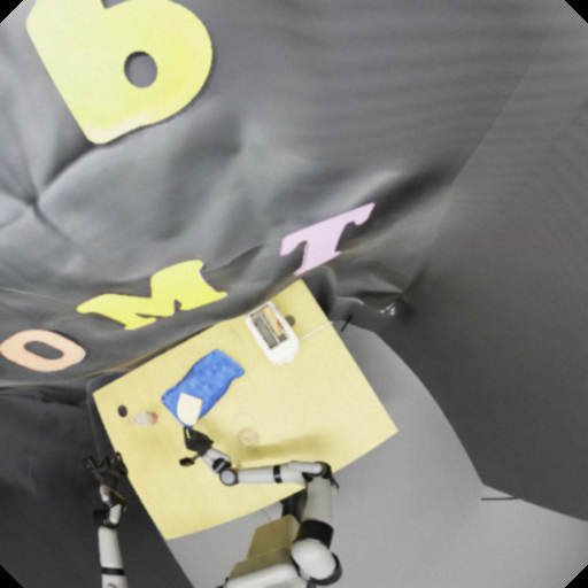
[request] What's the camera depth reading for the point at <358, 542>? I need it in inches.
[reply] 52.8 inches
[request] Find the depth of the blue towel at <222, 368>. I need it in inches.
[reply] 41.7 inches
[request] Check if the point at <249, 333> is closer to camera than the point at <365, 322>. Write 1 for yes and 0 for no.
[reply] 1
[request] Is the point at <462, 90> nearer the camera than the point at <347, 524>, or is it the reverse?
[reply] The point at <462, 90>
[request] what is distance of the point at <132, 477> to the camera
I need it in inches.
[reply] 35.6 inches
